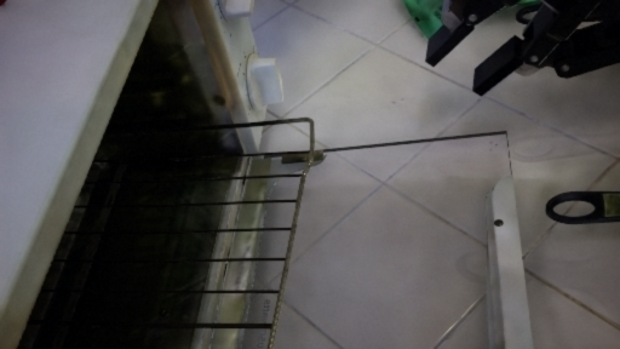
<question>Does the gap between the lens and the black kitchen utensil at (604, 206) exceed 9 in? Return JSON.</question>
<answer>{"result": true}</answer>
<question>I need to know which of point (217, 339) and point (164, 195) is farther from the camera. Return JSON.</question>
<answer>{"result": "point (164, 195)"}</answer>
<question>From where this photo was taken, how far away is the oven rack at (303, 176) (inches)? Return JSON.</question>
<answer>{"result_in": 17.0}</answer>
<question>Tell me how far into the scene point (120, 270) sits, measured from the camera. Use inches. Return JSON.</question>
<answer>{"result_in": 18.0}</answer>
